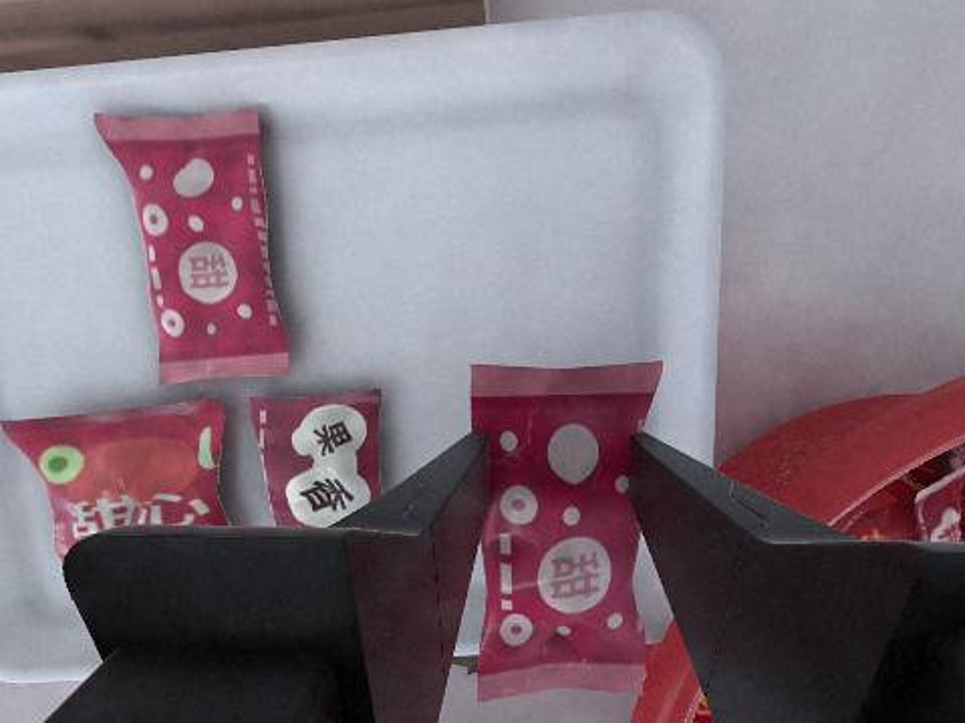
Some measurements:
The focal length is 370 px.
the sweet at (943, 524) left/right from fingers	right 0.207 m
Image vertical correction to aim the jaws at the sweet at (943, 524)	down
